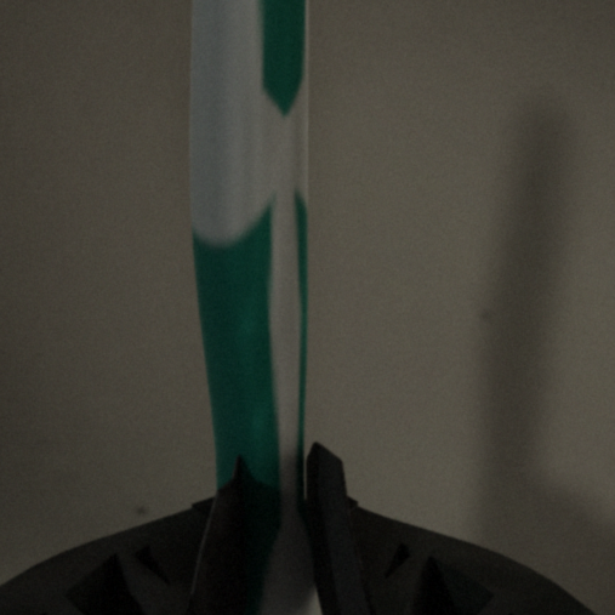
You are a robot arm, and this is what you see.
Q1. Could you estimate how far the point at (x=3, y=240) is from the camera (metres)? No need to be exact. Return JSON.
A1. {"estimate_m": 0.17}

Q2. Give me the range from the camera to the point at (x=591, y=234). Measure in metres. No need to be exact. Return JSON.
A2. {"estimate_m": 0.18}

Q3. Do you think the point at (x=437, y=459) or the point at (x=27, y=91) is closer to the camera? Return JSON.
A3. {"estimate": "point at (x=27, y=91)"}

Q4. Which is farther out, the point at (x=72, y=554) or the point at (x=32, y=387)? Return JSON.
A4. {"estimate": "point at (x=32, y=387)"}

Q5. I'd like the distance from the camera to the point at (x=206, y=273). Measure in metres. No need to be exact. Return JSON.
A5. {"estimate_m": 0.10}

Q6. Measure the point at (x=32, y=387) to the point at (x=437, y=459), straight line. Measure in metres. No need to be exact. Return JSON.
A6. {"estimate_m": 0.08}

